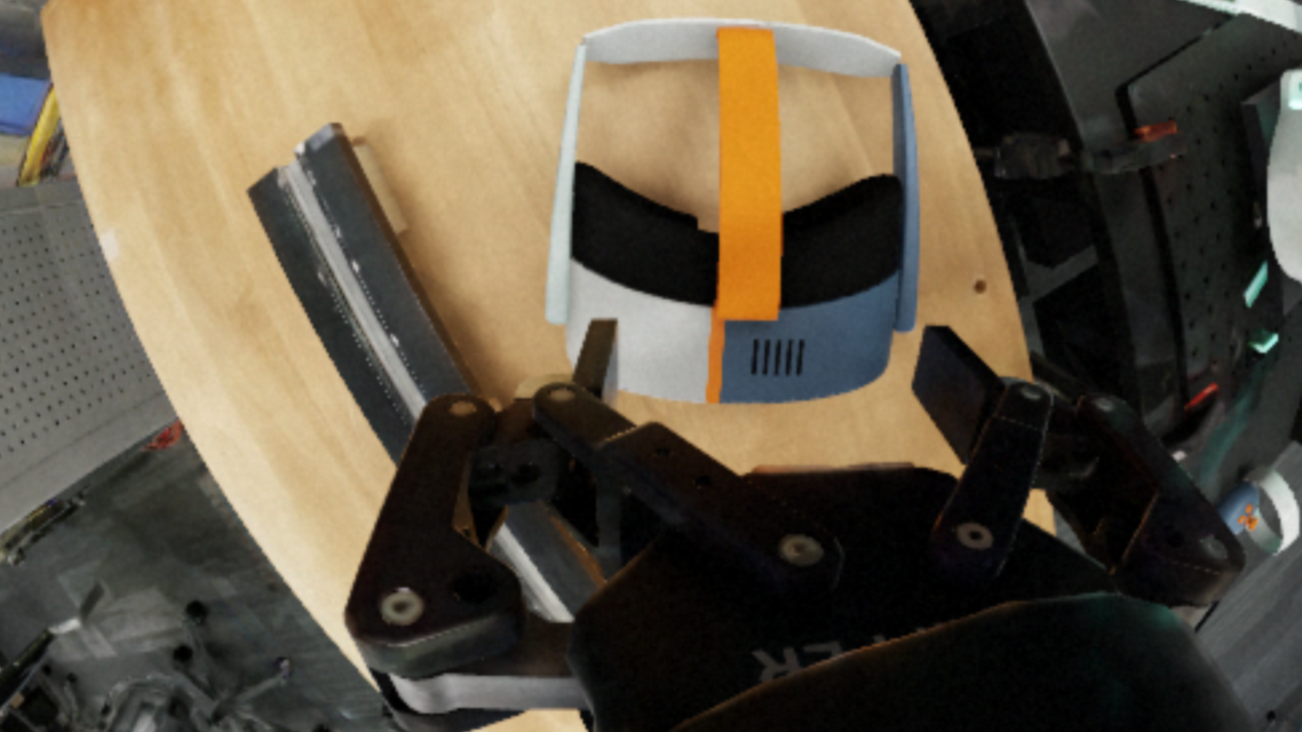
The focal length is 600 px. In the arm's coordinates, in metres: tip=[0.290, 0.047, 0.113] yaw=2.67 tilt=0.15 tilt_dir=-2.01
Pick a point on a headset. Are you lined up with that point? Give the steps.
Headset: at (712, 295)
Going straight down, the gripper lands at: (739, 287)
Gap right in the picture ≈ -0.010 m
Gap up in the picture ≈ -0.007 m
Picture right, in the arm's axes = (cos(yaw), sin(yaw)) = (cos(2.67), sin(2.67)) = (-0.891, 0.454)
Picture up, in the arm's axes = (-sin(yaw), cos(yaw)) = (-0.454, -0.891)
Move = gap right × picture right + gap up × picture up = -0.010 × (-0.891, 0.454) + (-0.007) × (-0.454, -0.891) = (0.012, 0.002) m
Target = tip + move = (0.290, 0.047) + (0.012, 0.002) = (0.302, 0.049) m
Distance to move = √(0.012² + 0.002²) = 0.012 m
Lined up (within 0.02 m)? 0.012 < 0.02, so yes
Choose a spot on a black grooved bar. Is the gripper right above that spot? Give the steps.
Black grooved bar: at (362, 276)
Going straight down, the gripper lands at: (739, 287)
Gap right in the picture ≈ -0.183 m
Gap up in the picture ≈ -0.007 m
Picture right, in the arm's axes = (cos(yaw), sin(yaw)) = (cos(2.67), sin(2.67)) = (-0.891, 0.454)
Picture up, in the arm's axes = (-sin(yaw), cos(yaw)) = (-0.454, -0.891)
Move = gap right × picture right + gap up × picture up = -0.183 × (-0.891, 0.454) + (-0.007) × (-0.454, -0.891) = (0.166, -0.077) m
Target = tip + move = (0.290, 0.047) + (0.166, -0.077) = (0.456, -0.030) m
Distance to move = √(0.166² + (-0.077)²) = 0.183 m
Lined up (within 0.02 m)? 0.183 ≥ 0.02, so no
